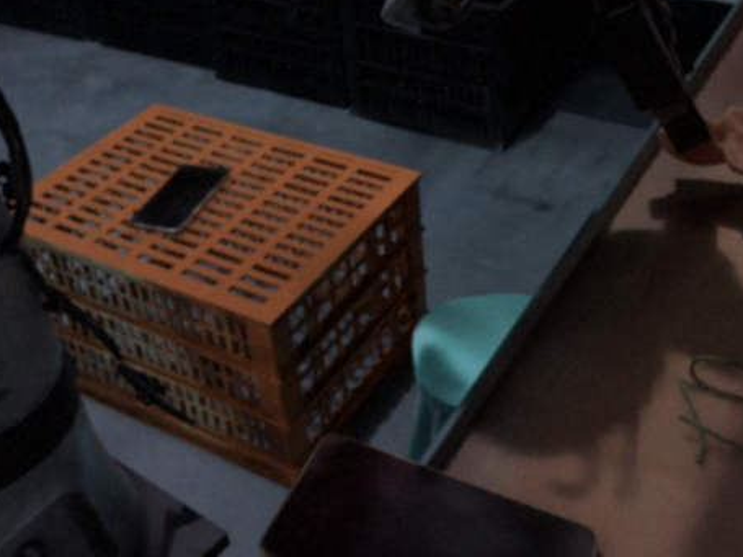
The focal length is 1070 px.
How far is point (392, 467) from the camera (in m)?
0.523
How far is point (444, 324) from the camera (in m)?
1.201
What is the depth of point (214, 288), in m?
1.245
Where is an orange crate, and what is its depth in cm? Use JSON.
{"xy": [275, 330], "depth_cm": 120.3}
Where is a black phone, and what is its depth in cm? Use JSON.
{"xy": [178, 200], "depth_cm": 138.4}
